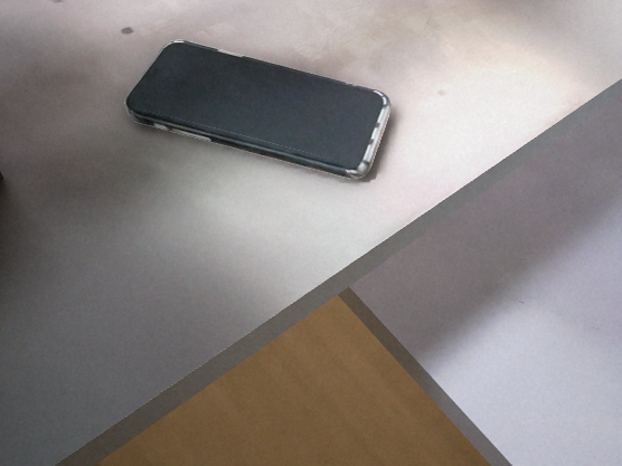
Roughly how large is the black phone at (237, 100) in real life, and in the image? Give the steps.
Actual span ≈ 14.1 cm
Opposite edges: (140, 75), (381, 139)
Span in the image = √((381 - 140)² + (139 - 75)²) = 249 px
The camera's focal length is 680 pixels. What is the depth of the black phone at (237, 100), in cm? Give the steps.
Depth = focal length · actual span / span in the image = 680 · 14.1 / 249 = 38.5 cm
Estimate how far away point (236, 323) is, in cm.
31.4
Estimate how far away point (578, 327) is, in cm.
45.6
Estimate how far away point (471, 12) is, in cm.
49.0
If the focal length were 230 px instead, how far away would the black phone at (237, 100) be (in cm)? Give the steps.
Depth = focal length · actual span / span in the image = 230 · 14.1 / 249 = 13.0 cm
